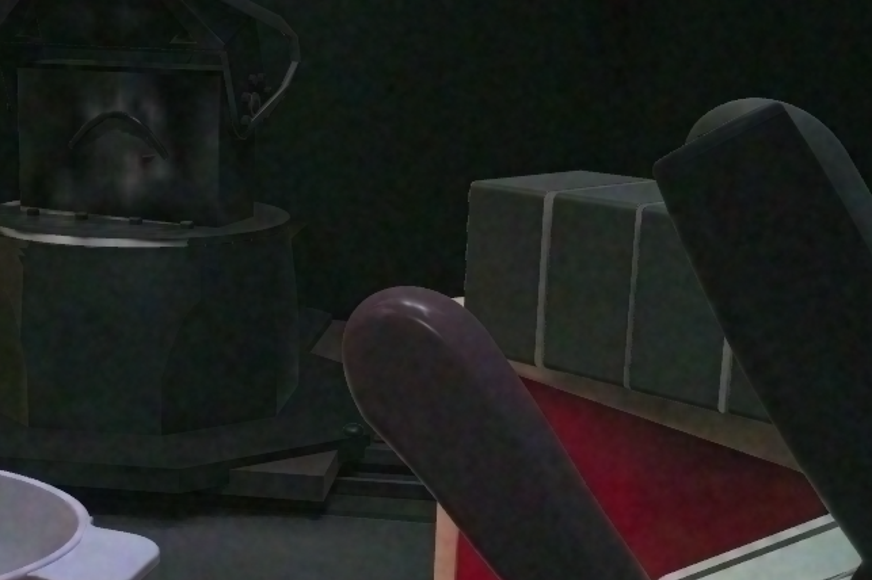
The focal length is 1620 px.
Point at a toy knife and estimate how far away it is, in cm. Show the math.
Pixel: (525, 525)
Edges: (466, 537), (574, 465)
Size in pixels = sqrt((574 - 466)^2 + (537 - 465)^2) = 130 px
Real size ≈ 1.5 cm
Depth = focal length * real size / size in pixels = 1620 * 1.5 / 130 = 18.7 cm
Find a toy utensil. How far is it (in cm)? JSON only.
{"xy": [745, 259], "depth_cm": 15.6}
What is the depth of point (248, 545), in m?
0.557
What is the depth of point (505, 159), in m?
0.764
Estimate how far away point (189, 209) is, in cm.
62.0
